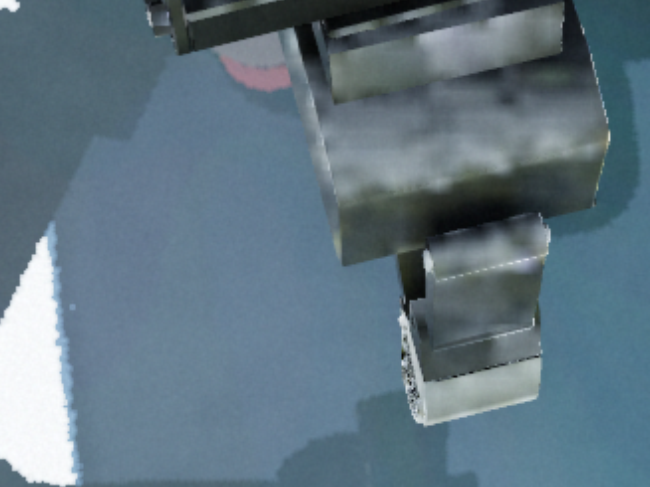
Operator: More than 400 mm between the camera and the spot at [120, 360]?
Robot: yes
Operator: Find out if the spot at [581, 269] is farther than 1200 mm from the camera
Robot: no
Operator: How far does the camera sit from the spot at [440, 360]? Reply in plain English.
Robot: It's roughly 445 mm from the lens.
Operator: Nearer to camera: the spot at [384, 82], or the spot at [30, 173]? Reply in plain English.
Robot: Pretty sure it's the spot at [384, 82].
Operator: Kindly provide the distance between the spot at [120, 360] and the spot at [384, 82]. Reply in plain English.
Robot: About 245 mm.
